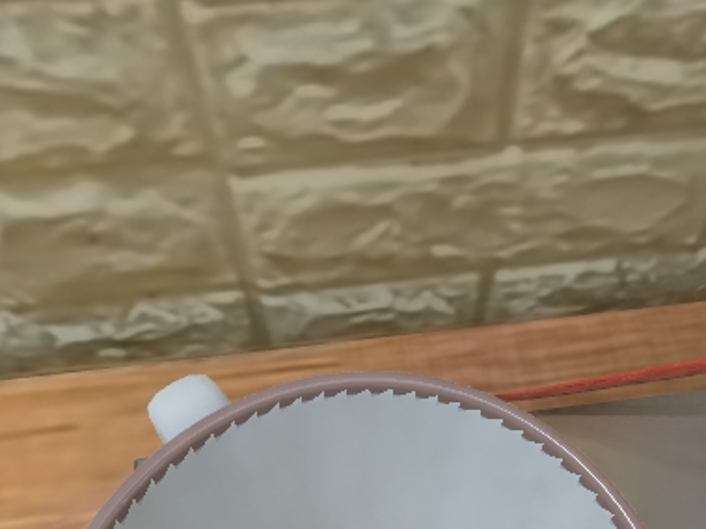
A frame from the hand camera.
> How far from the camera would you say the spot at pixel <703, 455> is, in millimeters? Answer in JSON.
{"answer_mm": 242}
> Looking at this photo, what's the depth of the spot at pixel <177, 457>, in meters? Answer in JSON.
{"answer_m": 0.126}
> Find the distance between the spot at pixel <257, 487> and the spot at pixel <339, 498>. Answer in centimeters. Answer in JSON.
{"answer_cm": 1.8}
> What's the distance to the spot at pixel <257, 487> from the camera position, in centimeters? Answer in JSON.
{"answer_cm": 14.3}
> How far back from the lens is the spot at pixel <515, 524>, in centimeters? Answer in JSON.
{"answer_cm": 14.2}
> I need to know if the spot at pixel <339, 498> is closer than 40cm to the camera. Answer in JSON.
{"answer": true}
